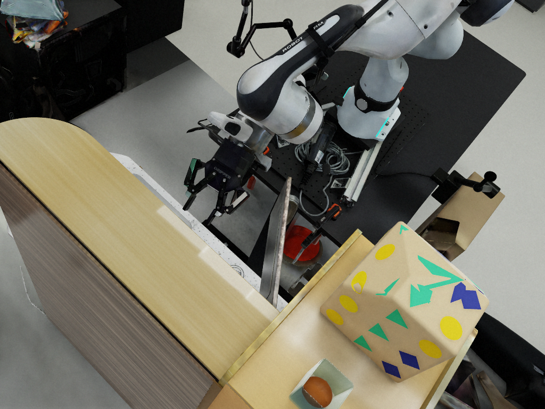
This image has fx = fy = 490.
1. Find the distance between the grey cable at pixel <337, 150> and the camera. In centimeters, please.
141 centimeters
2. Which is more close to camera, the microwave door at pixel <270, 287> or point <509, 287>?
The microwave door at pixel <270, 287>
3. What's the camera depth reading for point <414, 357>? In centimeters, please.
72 centimeters
